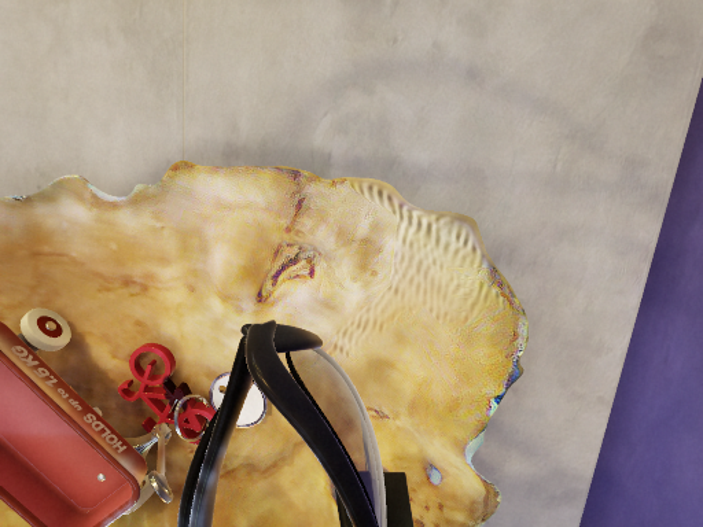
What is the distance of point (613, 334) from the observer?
236mm

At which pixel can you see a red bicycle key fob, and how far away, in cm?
(186, 419), 23.5 cm

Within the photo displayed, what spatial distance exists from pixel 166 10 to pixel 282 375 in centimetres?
17.7

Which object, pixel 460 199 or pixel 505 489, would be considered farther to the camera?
pixel 505 489

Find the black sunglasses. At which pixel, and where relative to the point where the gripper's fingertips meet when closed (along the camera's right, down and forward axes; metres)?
[338,423], offset (-0.010, -0.037, -0.042)

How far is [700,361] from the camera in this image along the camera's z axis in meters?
0.223

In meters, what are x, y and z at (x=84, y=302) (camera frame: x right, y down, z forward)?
(-0.123, 0.018, 0.220)

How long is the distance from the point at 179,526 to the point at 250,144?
15.1 centimetres

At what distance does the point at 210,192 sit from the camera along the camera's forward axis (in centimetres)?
17.6

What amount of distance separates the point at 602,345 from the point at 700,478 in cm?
7.0

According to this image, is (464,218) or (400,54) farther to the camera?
(400,54)

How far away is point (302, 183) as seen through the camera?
17.1 centimetres

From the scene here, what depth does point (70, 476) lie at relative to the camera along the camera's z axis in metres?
0.213

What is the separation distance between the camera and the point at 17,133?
21.3 cm

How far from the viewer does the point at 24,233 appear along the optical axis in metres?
0.184

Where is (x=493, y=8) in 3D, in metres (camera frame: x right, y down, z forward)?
(0.059, -0.106, 0.198)

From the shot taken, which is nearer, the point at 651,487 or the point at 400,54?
the point at 400,54

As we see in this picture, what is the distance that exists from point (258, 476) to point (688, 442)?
0.682 ft

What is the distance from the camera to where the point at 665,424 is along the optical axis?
245 mm
